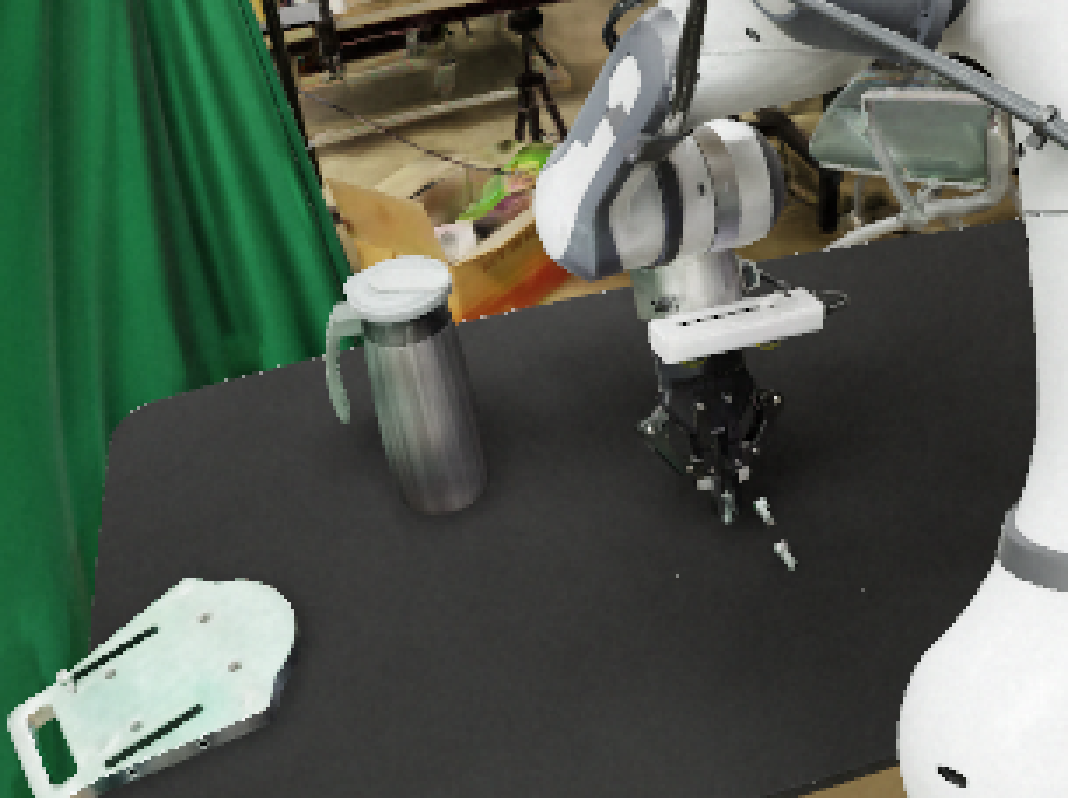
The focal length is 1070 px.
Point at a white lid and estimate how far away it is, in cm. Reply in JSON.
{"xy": [404, 299], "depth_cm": 84.3}
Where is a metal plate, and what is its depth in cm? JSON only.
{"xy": [152, 701], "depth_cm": 85.0}
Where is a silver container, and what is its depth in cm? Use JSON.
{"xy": [414, 418], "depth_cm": 91.8}
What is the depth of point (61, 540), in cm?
103.9
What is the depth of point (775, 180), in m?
0.73
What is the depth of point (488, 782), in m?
0.81
